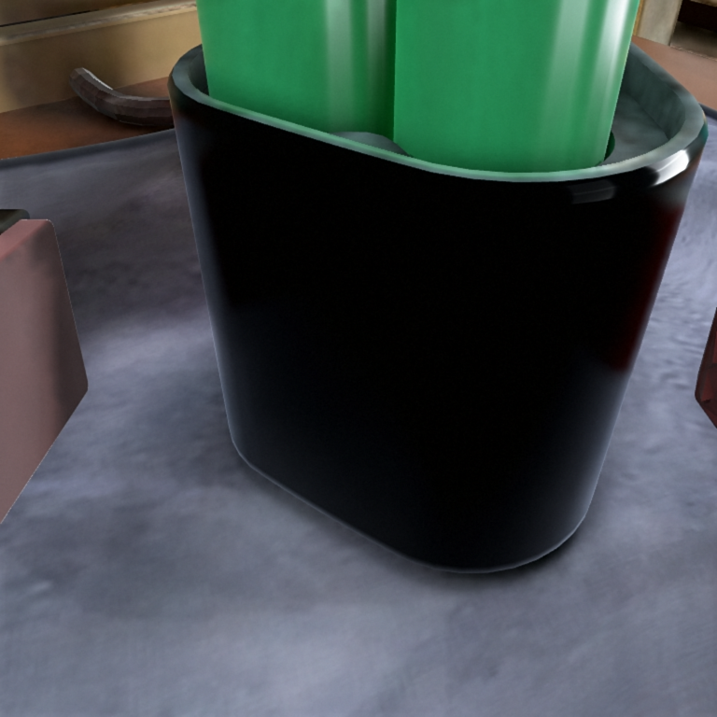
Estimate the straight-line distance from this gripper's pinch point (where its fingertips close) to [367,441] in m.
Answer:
0.02

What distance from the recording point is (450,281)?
0.05m

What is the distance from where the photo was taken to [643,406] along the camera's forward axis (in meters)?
0.10

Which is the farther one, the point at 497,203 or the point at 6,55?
the point at 6,55

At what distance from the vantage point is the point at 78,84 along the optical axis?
0.666 ft

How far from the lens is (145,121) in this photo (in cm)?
19.1

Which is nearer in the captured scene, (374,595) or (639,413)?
(374,595)

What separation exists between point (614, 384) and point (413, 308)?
0.02m

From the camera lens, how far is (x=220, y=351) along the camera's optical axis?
3.19 inches

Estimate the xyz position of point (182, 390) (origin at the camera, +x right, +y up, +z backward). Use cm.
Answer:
(-2.6, -0.5, -10.7)

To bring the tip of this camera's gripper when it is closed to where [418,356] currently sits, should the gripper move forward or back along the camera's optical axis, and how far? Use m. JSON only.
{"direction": "back", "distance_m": 0.019}

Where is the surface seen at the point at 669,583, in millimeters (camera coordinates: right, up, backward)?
(36, -26, -82)

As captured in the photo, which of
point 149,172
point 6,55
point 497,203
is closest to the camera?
point 497,203

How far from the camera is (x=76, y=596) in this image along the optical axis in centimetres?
8.1

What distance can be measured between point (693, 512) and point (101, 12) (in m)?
0.21

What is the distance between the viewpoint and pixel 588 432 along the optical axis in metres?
0.07

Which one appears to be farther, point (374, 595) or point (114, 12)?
point (114, 12)

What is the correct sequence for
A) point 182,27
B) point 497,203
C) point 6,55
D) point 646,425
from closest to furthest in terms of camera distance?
point 497,203
point 646,425
point 6,55
point 182,27

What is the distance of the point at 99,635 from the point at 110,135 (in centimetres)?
15.0

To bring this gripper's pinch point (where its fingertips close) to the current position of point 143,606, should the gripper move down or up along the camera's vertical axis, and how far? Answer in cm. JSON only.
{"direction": "down", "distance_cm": 3.3}

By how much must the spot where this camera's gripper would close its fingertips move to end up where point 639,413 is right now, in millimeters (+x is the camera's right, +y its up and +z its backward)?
(37, -13, -23)

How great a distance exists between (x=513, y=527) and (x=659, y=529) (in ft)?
0.08

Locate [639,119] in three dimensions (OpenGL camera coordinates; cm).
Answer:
(2.5, 2.2, -6.4)

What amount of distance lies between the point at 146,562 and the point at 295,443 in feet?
0.08

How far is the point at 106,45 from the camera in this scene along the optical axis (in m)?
0.21

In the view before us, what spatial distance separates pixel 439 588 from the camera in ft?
0.27

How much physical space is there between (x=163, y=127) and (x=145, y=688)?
6.27 inches
